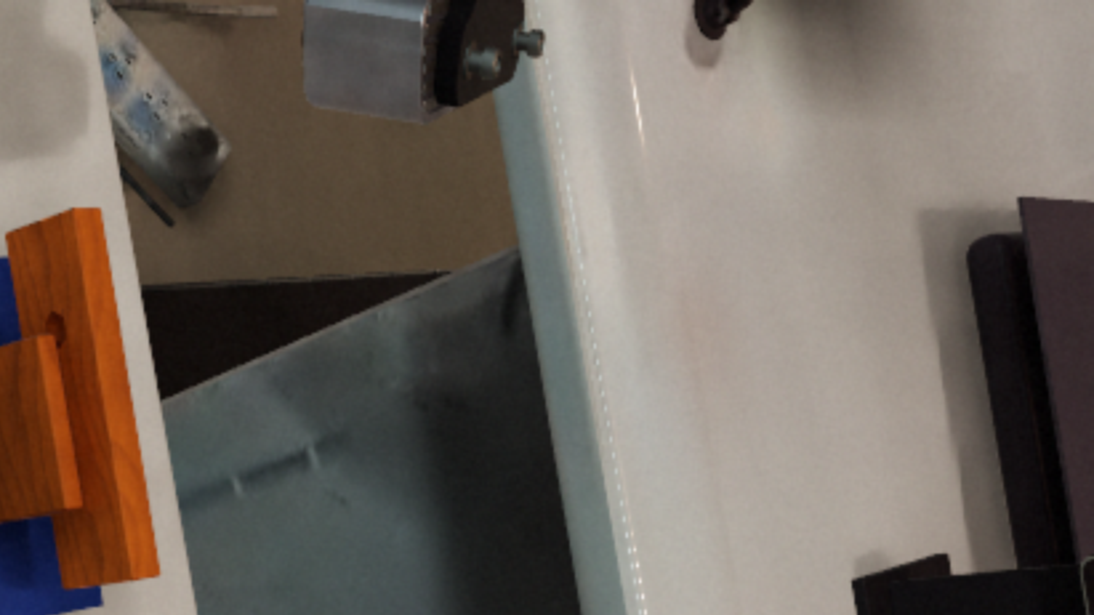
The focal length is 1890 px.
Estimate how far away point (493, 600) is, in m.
0.843
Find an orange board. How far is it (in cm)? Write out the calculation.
Pixel: (51, 256)
Edge pixels: (52, 216), (112, 582)
Apparent span = sqrt((112 - 52)^2 + (582 - 216)^2) = 371 px
True span: about 7.9 cm
Depth = focal length * true span / apparent span = 1890 * 7.9 / 371 = 40.2 cm
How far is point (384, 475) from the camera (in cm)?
88.1
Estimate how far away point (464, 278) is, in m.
0.840
